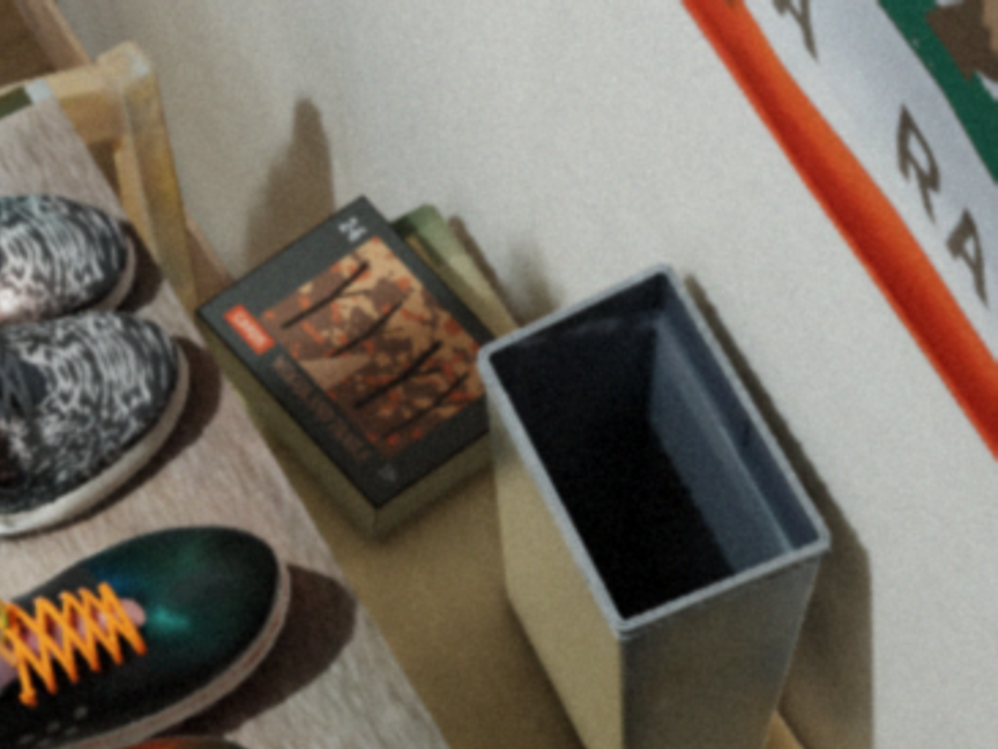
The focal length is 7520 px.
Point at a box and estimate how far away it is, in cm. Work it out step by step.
Position in the image: (318, 367)
Edges: (270, 257), (467, 476)
Apparent size = sqrt((467 - 270)**2 + (476 - 257)**2) = 295 px
True size ~ 20.2 cm
Depth = focal length * true size / apparent size = 7520 * 20.2 / 295 = 514.9 cm
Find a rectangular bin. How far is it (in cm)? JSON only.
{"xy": [630, 392], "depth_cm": 485.4}
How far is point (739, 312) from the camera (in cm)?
468.9
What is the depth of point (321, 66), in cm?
535.3
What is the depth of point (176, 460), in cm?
438.3
